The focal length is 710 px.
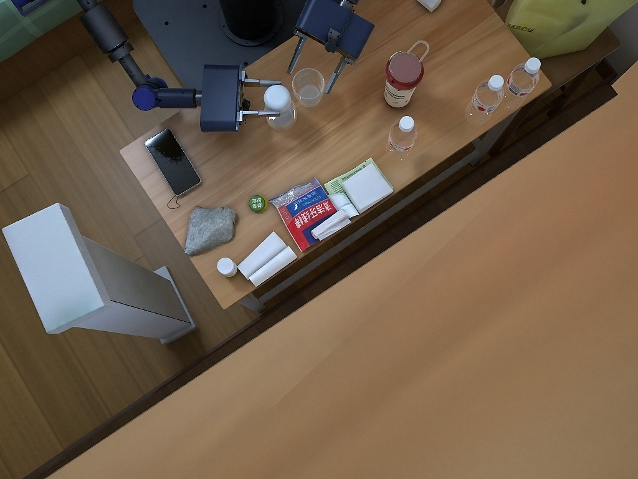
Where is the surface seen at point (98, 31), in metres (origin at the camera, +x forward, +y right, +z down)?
(1.606, -0.502, -0.472)

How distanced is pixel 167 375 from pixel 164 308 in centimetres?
45.1

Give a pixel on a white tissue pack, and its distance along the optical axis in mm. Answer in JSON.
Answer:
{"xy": [377, 188], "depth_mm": 1691}

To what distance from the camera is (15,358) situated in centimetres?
242.2

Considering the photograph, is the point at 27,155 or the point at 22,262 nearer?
the point at 22,262

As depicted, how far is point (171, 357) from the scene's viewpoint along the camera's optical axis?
7.916ft

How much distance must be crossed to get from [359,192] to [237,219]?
30.5cm

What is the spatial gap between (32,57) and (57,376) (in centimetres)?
109.7

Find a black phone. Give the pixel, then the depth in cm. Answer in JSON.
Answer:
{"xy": [166, 144], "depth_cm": 174.4}

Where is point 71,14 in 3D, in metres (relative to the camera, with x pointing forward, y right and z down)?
(2.276, -0.796, -0.724)

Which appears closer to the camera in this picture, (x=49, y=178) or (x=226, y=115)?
(x=226, y=115)

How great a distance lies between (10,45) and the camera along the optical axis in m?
2.225

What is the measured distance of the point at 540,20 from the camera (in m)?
1.719

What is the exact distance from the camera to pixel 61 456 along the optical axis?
2.345 m

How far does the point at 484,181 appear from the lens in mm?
2487

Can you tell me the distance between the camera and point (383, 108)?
1760 mm

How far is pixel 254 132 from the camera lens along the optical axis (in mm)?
1757

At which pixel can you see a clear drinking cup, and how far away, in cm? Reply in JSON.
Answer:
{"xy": [311, 92], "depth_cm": 175.9}

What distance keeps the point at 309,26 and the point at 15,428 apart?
1.718 metres

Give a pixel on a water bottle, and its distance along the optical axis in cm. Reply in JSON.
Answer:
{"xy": [400, 145], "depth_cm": 158.9}

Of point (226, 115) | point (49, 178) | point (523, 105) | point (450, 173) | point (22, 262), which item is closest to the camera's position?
point (22, 262)

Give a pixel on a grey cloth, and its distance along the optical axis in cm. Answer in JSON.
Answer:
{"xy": [218, 226], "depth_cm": 169.0}
